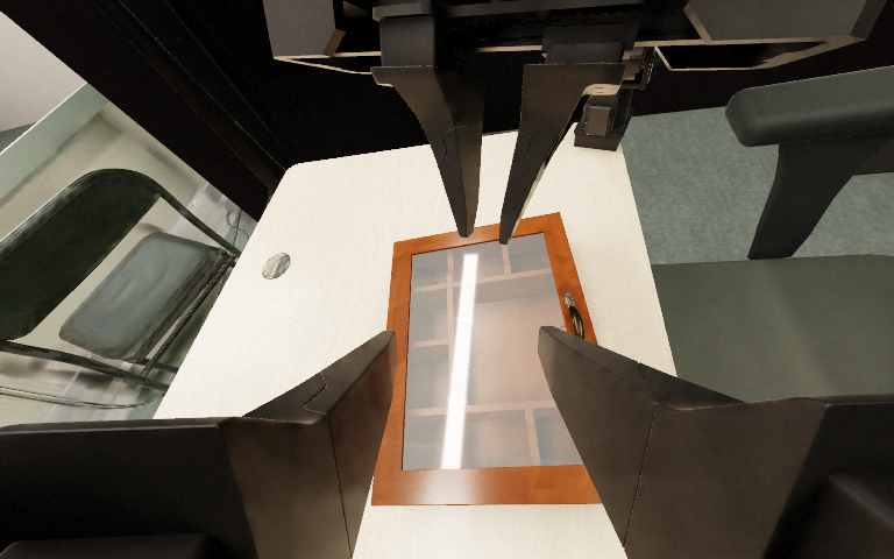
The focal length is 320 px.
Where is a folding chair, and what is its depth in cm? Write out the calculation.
Pixel: (119, 200)
Endpoints: (59, 362), (156, 181)
Size in pixels = sqrt((156 - 59)**2 + (362 - 181)**2) = 205 px
Actual size ~ 44.6 cm
Depth = focal length * actual size / size in pixels = 320 * 44.6 / 205 = 69.6 cm
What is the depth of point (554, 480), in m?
0.23
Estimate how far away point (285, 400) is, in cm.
6.0
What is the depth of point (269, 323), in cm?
44.5
